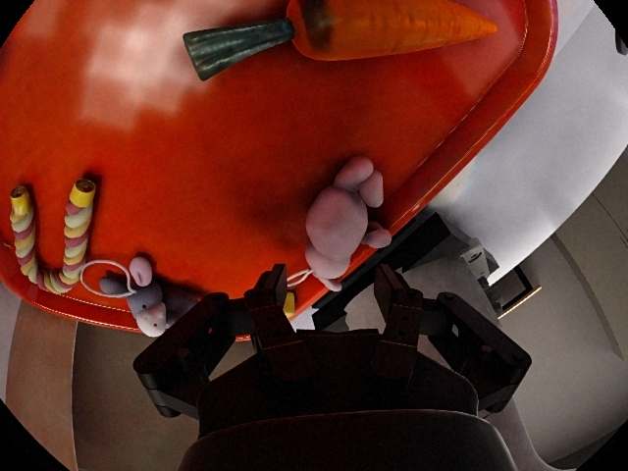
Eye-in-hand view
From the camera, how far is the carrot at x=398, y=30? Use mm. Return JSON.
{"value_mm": 59}

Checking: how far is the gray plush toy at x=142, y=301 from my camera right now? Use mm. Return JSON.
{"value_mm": 145}

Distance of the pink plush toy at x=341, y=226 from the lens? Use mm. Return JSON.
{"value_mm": 132}

